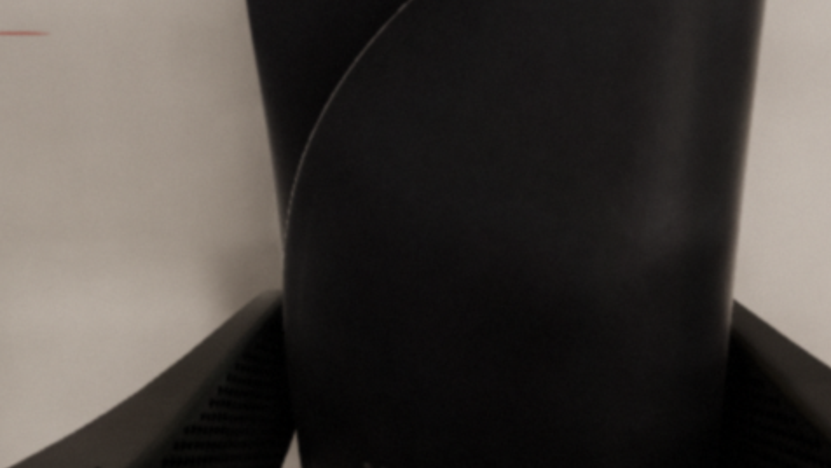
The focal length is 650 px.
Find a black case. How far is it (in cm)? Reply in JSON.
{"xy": [514, 110], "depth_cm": 7.0}
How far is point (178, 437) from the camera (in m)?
0.07
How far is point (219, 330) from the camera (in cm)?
9.8
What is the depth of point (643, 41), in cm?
6.6
